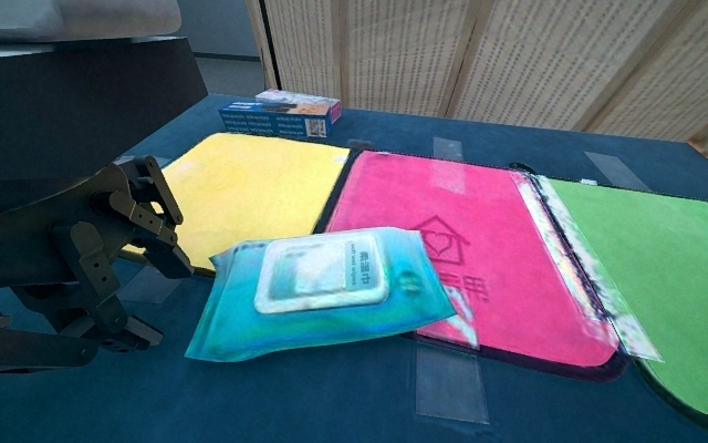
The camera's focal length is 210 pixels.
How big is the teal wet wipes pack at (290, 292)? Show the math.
True span ≈ 20.6 cm
Edges: (204, 307), (433, 268)
Span in pixels = √((433 - 204)² + (307 - 268)²) = 232 px
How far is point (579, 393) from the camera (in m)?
0.16
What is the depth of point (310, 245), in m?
0.19
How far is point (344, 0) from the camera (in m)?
0.80
